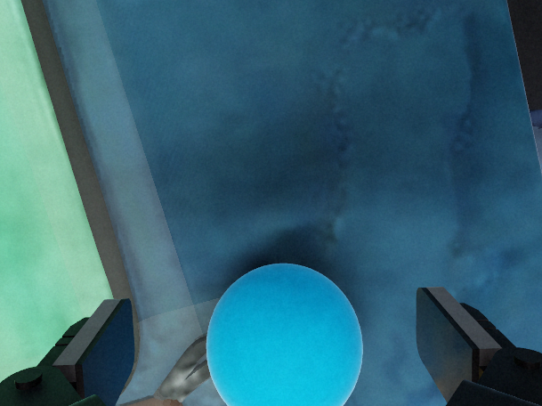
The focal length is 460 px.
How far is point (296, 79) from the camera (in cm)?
20.7
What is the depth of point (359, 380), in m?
0.222
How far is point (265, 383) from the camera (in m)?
0.156
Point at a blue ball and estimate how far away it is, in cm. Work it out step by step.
Position in the image: (289, 308)
Edge pixels: (207, 334), (361, 334)
Size in pixels = 361 - 207 = 154 px
True size ≈ 5.8 cm
Distance = focal length · true size / size in pixels = 460 · 5.8 / 154 = 17.3 cm
